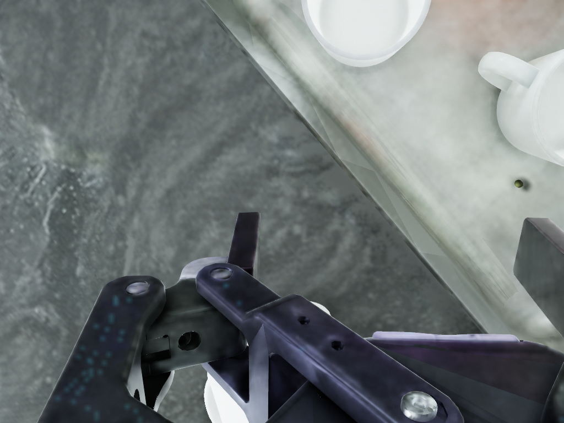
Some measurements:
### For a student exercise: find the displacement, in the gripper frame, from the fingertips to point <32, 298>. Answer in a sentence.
The fingertips will meet point <32, 298> after a gripper-frame move of 19.4 cm left, 10.0 cm down and 10.1 cm forward.

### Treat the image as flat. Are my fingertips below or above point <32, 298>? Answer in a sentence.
In the image, the fingertips are above point <32, 298>.

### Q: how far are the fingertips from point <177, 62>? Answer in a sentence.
The Euclidean distance from the gripper fingertips to point <177, 62> is 15.6 cm.

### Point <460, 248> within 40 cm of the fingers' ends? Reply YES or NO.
YES

